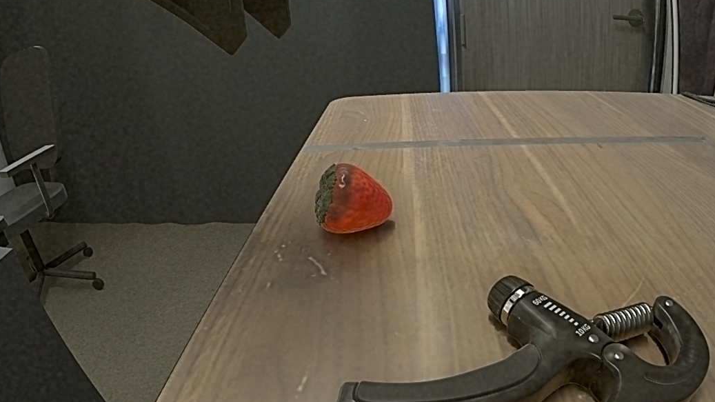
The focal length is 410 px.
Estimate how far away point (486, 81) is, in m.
1.637
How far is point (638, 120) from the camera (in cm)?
39.2
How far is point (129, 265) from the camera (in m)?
1.779
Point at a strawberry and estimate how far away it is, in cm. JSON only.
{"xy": [352, 190], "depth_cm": 23.2}
